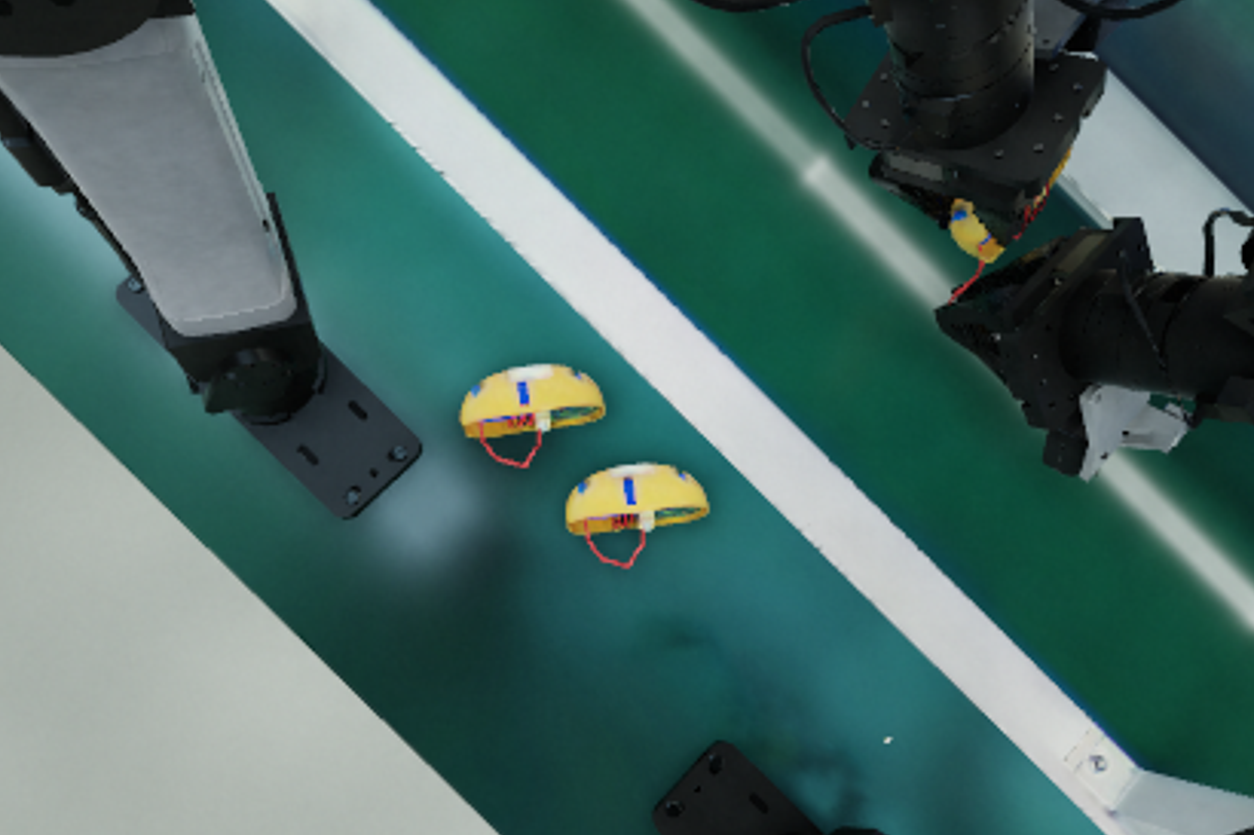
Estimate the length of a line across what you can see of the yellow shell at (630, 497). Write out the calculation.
Real span ≈ 8.6 cm
Edges: (566, 503), (703, 491)
Apparent span = √((703 − 566)² + (503 − 491)²) = 138 px
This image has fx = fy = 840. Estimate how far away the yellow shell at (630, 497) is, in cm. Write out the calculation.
Depth = focal length × real span ÷ apparent span = 840 × 8.6 ÷ 138 = 52.3 cm
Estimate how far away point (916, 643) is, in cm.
56.1
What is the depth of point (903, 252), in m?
0.603
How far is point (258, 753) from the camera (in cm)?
120.2
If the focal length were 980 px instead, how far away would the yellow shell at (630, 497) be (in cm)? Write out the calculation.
Depth = focal length × real span ÷ apparent span = 980 × 8.6 ÷ 138 = 61.1 cm
